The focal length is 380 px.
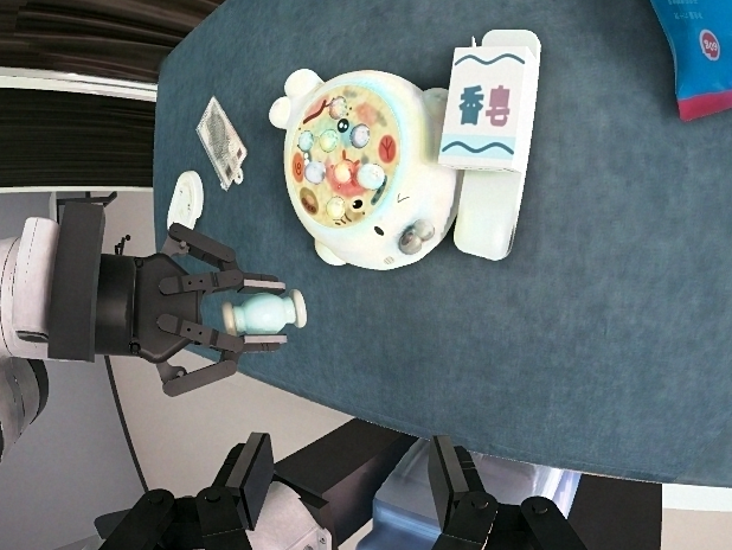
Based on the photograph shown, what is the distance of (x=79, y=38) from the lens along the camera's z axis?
1.736 feet

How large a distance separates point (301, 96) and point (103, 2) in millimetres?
591

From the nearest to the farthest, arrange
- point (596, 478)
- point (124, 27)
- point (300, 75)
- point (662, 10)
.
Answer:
point (662, 10) → point (300, 75) → point (596, 478) → point (124, 27)

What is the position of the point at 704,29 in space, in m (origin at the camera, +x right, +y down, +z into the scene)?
(0.235, -0.170, 0.144)

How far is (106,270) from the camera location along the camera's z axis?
0.21 metres

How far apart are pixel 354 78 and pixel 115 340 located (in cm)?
31.2

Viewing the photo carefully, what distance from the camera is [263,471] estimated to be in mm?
128

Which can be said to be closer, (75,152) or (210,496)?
(210,496)

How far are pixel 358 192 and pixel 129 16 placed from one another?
2.364 ft

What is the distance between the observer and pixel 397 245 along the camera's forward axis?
1.136ft

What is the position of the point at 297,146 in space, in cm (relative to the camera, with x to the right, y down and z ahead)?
(-7.5, -14.1, 39.1)

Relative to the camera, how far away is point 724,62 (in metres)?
0.15

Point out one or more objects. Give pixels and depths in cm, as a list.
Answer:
- white soap box (500,108): 24.5 cm
- flat packet (228,155): 56.0 cm
- mint-green toy hammer (274,317): 29.8 cm

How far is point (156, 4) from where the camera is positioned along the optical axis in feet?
1.86

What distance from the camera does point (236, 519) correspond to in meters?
0.09

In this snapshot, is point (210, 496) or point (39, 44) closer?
point (210, 496)

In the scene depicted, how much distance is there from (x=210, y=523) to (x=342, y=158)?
0.33 metres

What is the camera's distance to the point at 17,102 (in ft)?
1.82
